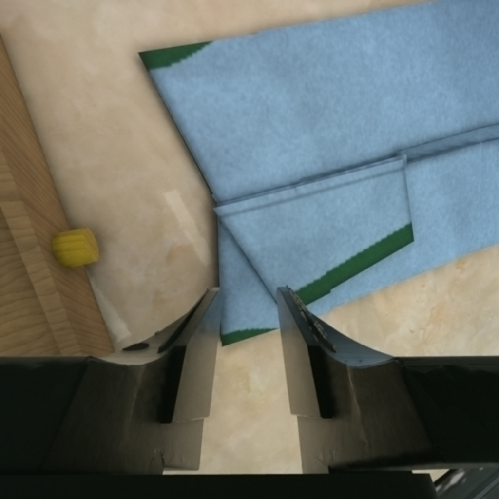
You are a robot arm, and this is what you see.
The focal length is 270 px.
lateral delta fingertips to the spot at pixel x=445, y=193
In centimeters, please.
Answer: It comes to 14.7 centimeters to the right.
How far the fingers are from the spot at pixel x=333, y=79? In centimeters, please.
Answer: My estimate: 13.5 centimeters.
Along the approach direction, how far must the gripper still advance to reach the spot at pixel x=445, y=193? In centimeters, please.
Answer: The spot at pixel x=445, y=193 is 8.1 centimeters ahead.
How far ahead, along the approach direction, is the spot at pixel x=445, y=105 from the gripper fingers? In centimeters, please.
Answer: I'd say 12.0 centimeters.
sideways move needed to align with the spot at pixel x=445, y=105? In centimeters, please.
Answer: 14.0 centimeters to the right, roughly.
